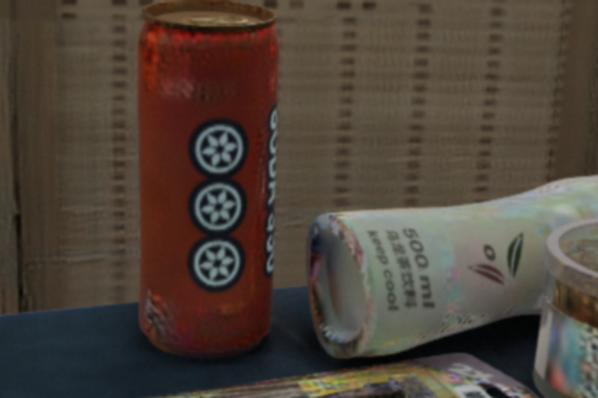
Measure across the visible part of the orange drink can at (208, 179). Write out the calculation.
Real size ≈ 5.7 cm
Edges: (138, 179), (275, 179)
Size in the image = 275 - 138 = 137 px
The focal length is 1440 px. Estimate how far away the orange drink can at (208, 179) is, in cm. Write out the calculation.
Depth = focal length × real size / size in the image = 1440 × 5.7 / 137 = 59.9 cm
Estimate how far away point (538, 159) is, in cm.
130.6
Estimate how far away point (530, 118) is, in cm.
129.0
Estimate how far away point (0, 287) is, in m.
1.246
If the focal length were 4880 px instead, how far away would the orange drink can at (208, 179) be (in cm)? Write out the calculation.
Depth = focal length × real size / size in the image = 4880 × 5.7 / 137 = 203.0 cm
